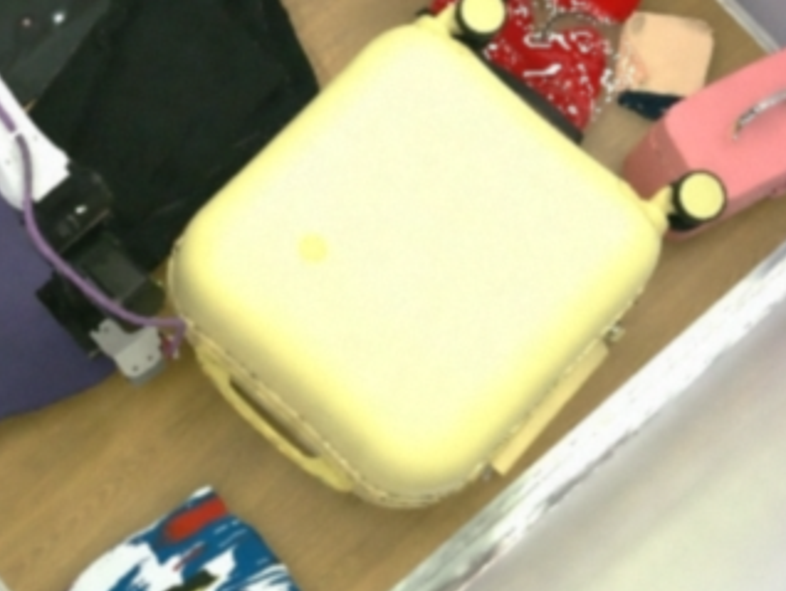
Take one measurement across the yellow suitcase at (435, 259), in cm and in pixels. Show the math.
Real span ≈ 42.0 cm
Edges: (282, 128), (580, 384)
Span in pixels = sqrt((580 - 282)^2 + (384 - 128)^2) = 393 px
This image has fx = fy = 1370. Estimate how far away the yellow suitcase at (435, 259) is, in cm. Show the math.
Distance from the camera = focal length * real span / span in pixels = 1370 * 42.0 / 393 = 146.4 cm
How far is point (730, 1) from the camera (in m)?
1.68
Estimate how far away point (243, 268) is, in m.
1.33
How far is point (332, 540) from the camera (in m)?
1.53
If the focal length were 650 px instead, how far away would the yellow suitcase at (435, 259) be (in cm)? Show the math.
Distance from the camera = focal length * real span / span in pixels = 650 * 42.0 / 393 = 69.5 cm
